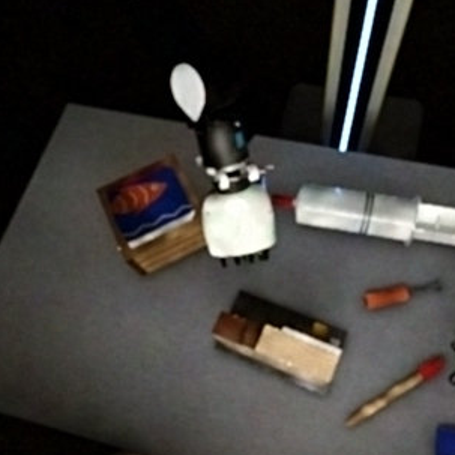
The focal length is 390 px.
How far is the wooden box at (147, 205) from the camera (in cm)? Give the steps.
Real size: about 12.4 cm
Edges: (115, 221), (183, 188)
Apparent size = sqrt((183 - 115)^2 + (221 - 188)^2) = 76 px
Distance = focal length * real size / apparent size = 390 * 12.4 / 76 = 63.6 cm
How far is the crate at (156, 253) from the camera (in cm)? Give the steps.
Real size: about 16.8 cm
Edges: (133, 172), (175, 259)
Apparent size = sqrt((175 - 133)^2 + (259 - 172)^2) = 97 px
Distance = focal length * real size / apparent size = 390 * 16.8 / 97 = 67.5 cm
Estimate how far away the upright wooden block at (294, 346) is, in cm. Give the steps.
Real size: about 16.5 cm
Edges: (219, 316), (336, 363)
Apparent size = sqrt((336 - 219)^2 + (363 - 316)^2) = 126 px
Distance = focal length * real size / apparent size = 390 * 16.5 / 126 = 51.1 cm
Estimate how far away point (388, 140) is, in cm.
137.2
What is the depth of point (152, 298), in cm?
69.9
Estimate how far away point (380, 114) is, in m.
1.407
